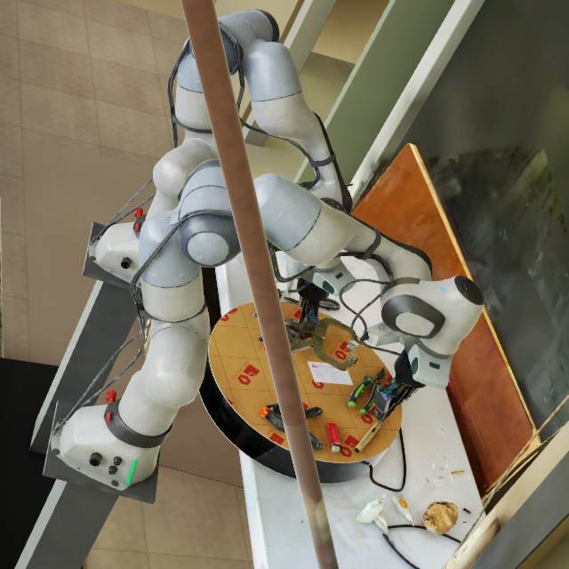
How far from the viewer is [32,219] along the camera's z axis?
390.9 centimetres

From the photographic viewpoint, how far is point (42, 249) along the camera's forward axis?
3.820 m

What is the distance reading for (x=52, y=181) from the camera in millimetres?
4097

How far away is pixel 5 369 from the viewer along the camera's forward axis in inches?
132.61

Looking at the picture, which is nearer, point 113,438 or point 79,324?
point 113,438

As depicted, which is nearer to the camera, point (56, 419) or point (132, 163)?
point (56, 419)

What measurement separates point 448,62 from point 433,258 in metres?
0.611

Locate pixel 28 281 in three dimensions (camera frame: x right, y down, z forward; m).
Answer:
(-0.815, -0.010, 3.683)

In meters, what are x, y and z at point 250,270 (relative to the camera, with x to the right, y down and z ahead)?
(-0.049, -0.020, 1.656)

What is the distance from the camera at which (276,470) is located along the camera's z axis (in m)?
2.512

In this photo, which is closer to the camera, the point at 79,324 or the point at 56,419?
the point at 56,419

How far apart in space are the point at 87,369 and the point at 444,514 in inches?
39.68

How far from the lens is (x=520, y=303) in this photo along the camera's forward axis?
2.897m

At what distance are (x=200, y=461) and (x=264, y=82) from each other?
1428 mm

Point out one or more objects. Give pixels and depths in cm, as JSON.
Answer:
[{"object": "crumpled brown paper ball", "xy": [440, 522], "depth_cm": 255.3}, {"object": "brown pipe", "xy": [230, 153], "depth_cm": 150.4}]

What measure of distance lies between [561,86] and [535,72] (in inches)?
5.22

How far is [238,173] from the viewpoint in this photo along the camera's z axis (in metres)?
1.528

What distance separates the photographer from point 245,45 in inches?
93.95
